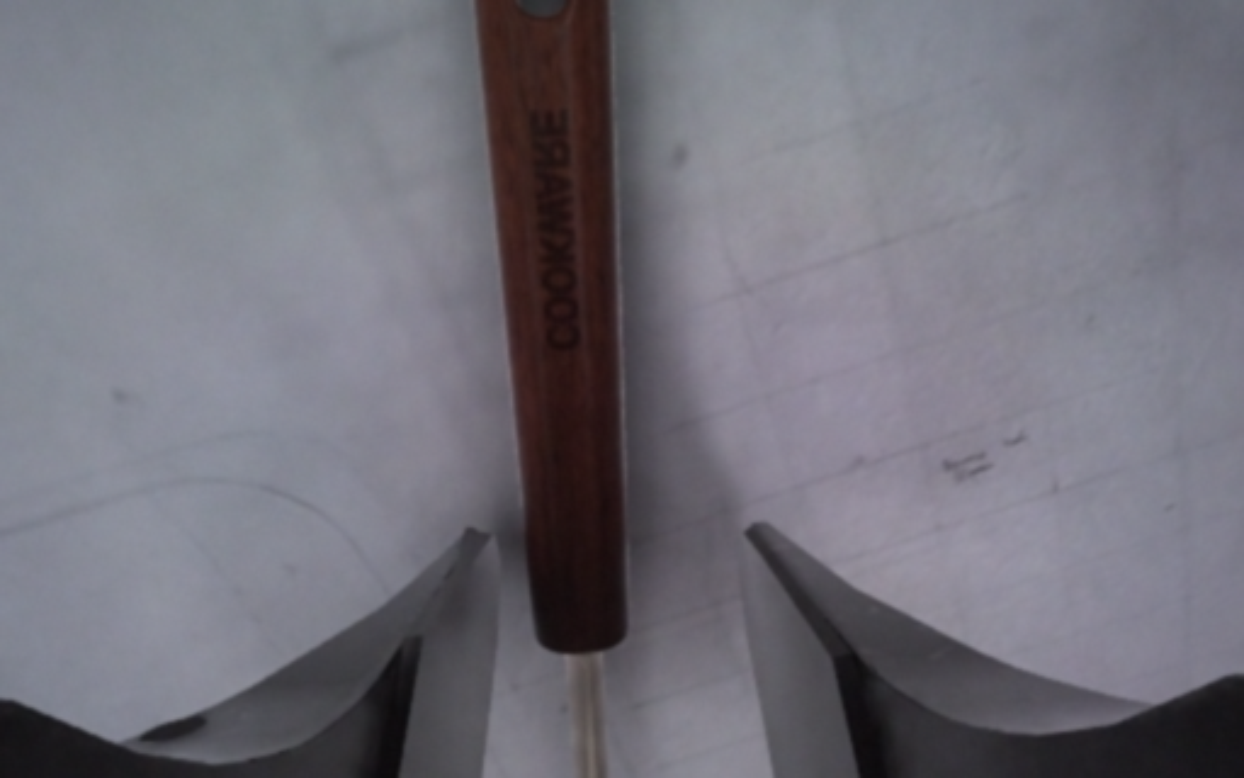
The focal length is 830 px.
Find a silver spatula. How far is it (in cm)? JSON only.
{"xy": [547, 74], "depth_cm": 10.2}
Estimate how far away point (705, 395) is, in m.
0.145
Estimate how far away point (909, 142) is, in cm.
13.0
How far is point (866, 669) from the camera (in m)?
0.083
